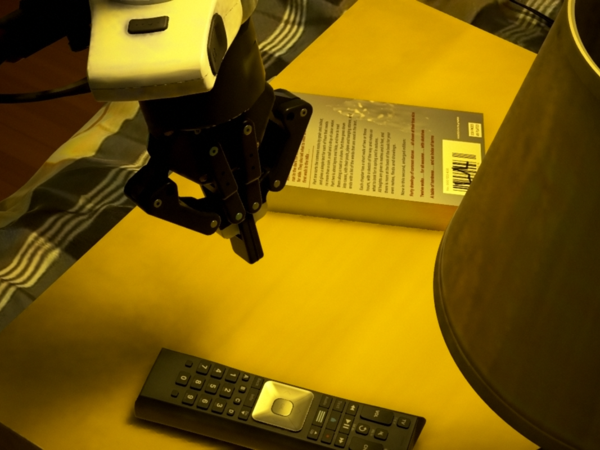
distance from the point at 17,17 to the remote located at 215,393? Report lengths in centimetres. Round it.
Answer: 27
How far does the camera sit from the point at 536,313? Report lengths in centimetres. Round it.
Answer: 59
Is distance camera to the remote located at 215,393 smaller than 68 cm? Return a boolean.
Answer: false
Estimate the distance that separates the point at 103,173 and the point at 536,313. Report lengths in centimetres. Round it.
Answer: 107
